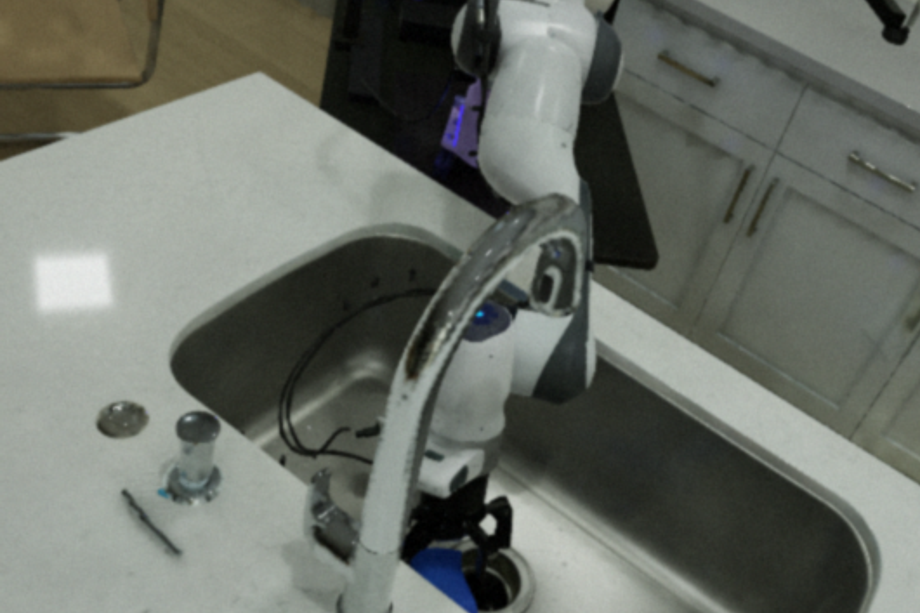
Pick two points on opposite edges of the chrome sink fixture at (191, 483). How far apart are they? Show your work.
Real span ≈ 5.4 cm
Edges: (161, 483), (223, 483)
Apparent span = 223 - 161 = 62 px
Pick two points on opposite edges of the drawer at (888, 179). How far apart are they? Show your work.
Real span ≈ 16.8 cm
Edges: (876, 204), (910, 137)
Apparent span = √((910 - 876)² + (204 - 137)²) = 75 px
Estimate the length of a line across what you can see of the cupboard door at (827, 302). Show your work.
Real span ≈ 47.0 cm
Edges: (731, 250), (909, 347)
Apparent span = √((909 - 731)² + (347 - 250)²) = 203 px
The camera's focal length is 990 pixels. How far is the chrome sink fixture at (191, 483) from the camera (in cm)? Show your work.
Depth = focal length · real span / apparent span = 990 · 5.4 / 62 = 86.2 cm
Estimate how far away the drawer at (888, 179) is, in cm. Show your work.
Depth = focal length · real span / apparent span = 990 · 16.8 / 75 = 221.8 cm
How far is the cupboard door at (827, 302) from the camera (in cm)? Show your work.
Depth = focal length · real span / apparent span = 990 · 47.0 / 203 = 229.2 cm
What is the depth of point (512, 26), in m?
1.195
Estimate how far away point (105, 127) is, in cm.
129.1
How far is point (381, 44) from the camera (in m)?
2.000
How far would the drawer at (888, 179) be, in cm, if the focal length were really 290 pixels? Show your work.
Depth = focal length · real span / apparent span = 290 · 16.8 / 75 = 65.0 cm
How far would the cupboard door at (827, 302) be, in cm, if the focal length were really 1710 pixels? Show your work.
Depth = focal length · real span / apparent span = 1710 · 47.0 / 203 = 395.9 cm
